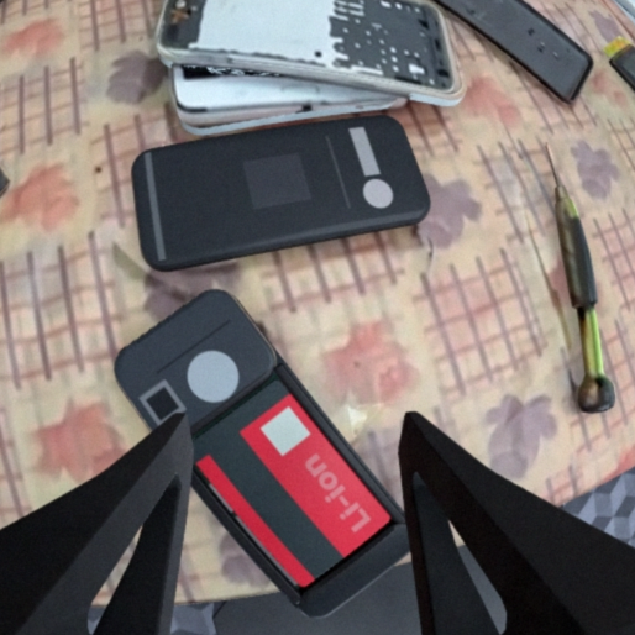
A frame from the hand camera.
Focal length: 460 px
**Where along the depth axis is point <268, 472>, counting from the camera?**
Close to 14.3cm.

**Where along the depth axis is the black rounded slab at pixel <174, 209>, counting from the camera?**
Close to 16.2cm.

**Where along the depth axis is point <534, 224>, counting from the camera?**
Close to 19.7cm.

